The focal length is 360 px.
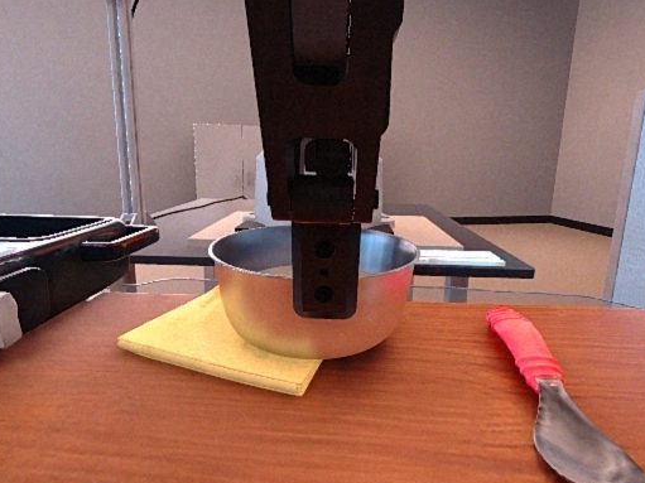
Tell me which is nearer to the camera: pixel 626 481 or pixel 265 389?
pixel 626 481

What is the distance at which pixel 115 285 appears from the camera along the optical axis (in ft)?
1.666

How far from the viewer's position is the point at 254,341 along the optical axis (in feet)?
0.581

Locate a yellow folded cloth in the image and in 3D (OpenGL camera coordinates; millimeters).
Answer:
(195, 341), at (-65, -51, -192)

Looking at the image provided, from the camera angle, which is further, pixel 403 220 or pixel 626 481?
pixel 403 220

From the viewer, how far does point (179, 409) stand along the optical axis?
0.155m

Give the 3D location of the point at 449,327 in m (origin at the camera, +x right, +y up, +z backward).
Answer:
(0.080, -0.053, -0.226)

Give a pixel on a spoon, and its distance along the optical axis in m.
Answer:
[576,444], 0.135 m

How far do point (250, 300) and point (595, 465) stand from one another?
0.143 m

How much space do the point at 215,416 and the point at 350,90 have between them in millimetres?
139

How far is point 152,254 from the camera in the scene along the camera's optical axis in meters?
0.394

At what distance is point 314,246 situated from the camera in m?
0.110

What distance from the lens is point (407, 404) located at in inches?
6.21

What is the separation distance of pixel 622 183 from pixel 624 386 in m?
0.424

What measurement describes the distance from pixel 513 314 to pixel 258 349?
0.147 meters

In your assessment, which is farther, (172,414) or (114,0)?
(114,0)

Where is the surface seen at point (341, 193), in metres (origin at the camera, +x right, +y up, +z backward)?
(0.005, 0.011, -0.083)

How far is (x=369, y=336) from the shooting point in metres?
0.173

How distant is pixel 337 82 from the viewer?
0.064 m
